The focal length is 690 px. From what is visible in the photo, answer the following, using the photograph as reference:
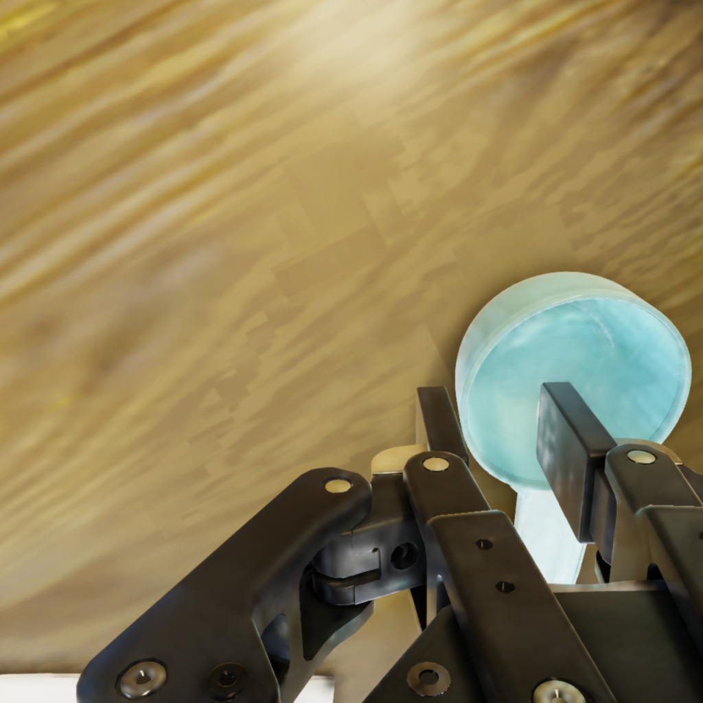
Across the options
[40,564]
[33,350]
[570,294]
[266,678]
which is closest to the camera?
[266,678]

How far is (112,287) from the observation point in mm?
192

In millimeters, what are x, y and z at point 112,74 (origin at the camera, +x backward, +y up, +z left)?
(-174, 70, 60)

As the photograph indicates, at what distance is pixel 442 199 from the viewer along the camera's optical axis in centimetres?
19.2

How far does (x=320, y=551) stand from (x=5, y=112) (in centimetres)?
13.7

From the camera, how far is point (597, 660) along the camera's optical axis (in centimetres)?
8.3

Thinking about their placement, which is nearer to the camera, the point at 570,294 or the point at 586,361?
the point at 570,294

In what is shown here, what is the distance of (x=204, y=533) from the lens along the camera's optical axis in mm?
220

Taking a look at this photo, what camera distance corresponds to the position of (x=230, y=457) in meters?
0.212

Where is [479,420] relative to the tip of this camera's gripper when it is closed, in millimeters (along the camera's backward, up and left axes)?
(-31, -3, -3)

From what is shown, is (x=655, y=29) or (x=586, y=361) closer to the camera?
(x=655, y=29)

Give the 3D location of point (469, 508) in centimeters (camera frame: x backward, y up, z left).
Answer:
(-11.1, -2.5, -1.9)

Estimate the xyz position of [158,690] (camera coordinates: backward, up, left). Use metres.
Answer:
(-0.079, -0.039, 0.022)

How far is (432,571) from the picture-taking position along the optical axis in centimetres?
10.3

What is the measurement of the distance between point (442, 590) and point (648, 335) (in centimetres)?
11.9

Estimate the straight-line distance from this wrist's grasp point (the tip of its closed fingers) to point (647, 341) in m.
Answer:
0.056

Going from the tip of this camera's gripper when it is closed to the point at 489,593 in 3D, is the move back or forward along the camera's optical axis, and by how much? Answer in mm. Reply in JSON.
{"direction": "back", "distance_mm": 85}

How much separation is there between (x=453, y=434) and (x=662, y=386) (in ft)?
0.265

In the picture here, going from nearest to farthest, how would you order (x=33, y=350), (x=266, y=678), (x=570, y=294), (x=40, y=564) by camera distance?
(x=266, y=678) → (x=570, y=294) → (x=33, y=350) → (x=40, y=564)

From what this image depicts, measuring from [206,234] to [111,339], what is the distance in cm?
4.1

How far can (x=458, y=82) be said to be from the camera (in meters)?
0.183

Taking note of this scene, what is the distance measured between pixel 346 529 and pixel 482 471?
11.8 cm

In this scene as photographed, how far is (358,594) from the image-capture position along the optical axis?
12.1 cm

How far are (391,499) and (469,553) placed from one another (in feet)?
0.106

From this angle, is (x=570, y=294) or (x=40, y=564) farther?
(x=40, y=564)

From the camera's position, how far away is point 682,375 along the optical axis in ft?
0.589

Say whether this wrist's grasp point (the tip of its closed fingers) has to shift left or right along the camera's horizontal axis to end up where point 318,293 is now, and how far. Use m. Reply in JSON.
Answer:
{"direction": "left", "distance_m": 0.044}
